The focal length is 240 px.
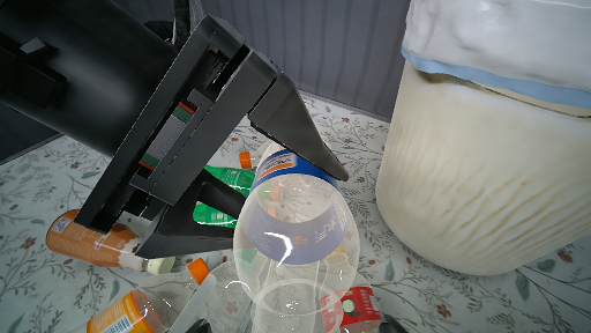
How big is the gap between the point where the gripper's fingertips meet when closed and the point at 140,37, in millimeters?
124

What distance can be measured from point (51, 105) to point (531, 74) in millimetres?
227

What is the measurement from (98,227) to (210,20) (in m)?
0.10

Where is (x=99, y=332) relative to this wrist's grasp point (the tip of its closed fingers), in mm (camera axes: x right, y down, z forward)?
(-184, 96, 140)

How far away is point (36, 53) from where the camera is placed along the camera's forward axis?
0.07 meters

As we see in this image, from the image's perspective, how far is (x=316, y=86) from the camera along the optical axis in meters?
0.65

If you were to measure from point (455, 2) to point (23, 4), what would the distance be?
21.0 cm

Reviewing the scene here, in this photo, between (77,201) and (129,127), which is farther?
(77,201)

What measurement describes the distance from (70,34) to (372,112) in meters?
0.59

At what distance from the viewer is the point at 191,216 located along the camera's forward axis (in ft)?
0.41

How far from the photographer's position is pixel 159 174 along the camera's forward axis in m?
0.09

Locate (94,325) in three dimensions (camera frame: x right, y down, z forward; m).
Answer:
(-0.194, 0.153, 0.231)

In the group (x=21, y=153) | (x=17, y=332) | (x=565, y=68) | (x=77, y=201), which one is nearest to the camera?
(x=565, y=68)

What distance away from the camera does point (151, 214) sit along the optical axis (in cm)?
12.8

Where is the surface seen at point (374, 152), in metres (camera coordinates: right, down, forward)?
(0.159, -0.029, 0.482)

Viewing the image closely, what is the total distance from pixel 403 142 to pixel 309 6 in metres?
0.44

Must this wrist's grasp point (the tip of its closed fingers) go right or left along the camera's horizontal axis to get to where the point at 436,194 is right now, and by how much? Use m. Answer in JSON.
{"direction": "right", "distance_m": 0.148}

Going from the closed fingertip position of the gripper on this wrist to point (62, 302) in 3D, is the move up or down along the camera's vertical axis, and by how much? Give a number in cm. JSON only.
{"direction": "down", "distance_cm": 11.0}

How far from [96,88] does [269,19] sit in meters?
0.64

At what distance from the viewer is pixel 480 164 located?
0.651 ft

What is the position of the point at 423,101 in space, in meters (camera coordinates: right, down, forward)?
(0.118, -0.061, 0.223)

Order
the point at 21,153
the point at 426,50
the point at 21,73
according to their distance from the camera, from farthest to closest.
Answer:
1. the point at 21,153
2. the point at 426,50
3. the point at 21,73

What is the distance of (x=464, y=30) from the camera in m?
0.15

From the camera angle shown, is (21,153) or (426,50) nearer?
(426,50)

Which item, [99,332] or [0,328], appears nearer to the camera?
[99,332]

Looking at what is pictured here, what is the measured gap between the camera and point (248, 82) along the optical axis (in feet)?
0.27

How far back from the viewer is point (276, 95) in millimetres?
86
